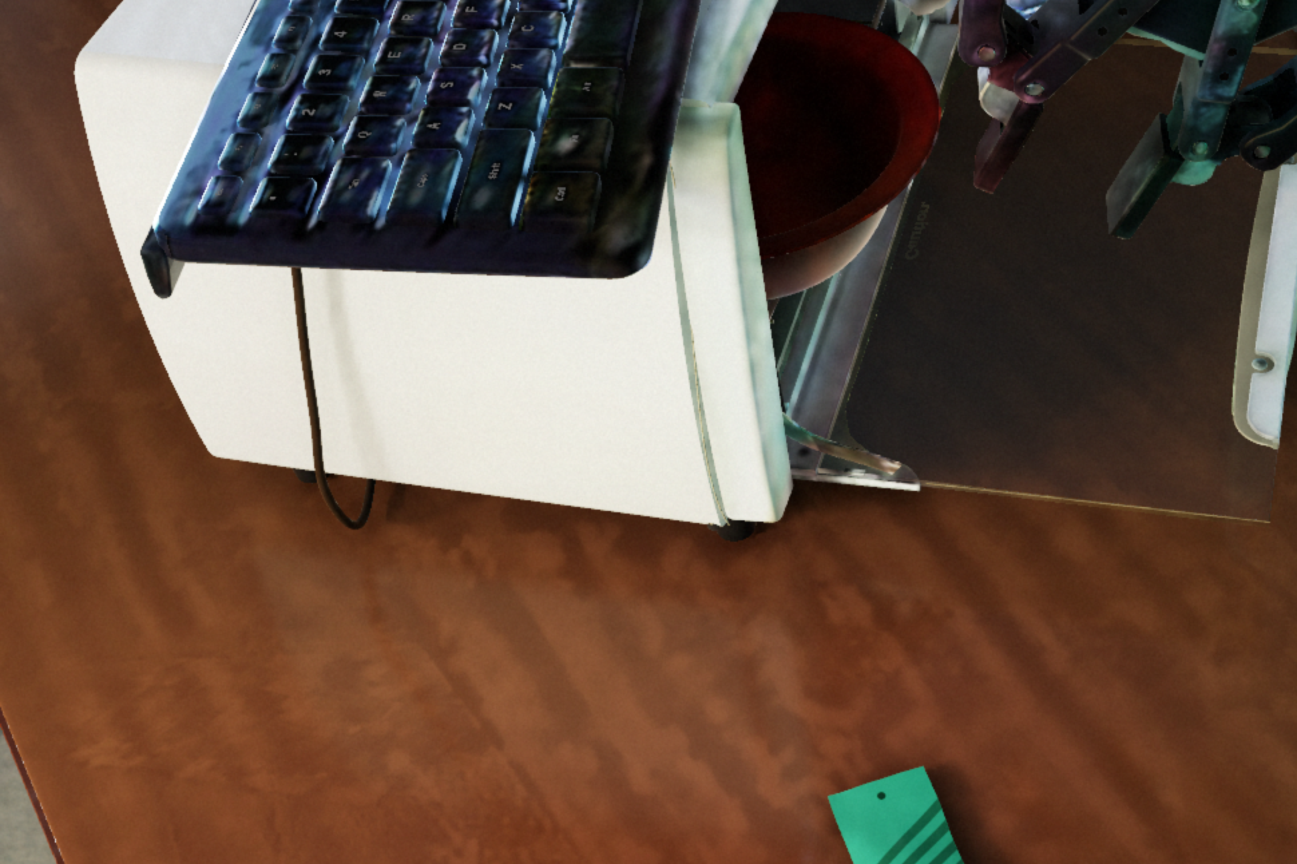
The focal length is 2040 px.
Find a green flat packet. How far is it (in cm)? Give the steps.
Location: (896, 831)
Edges: (850, 855), (945, 817)
Size in the image = √((945 − 850)² + (855 − 817)²) = 102 px
Physical size ≈ 3.3 cm
Depth = focal length × physical size / size in the image = 2040 × 3.3 / 102 = 66.0 cm
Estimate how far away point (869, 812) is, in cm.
65.8
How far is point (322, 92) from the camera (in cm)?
60.8
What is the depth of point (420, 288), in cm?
67.2
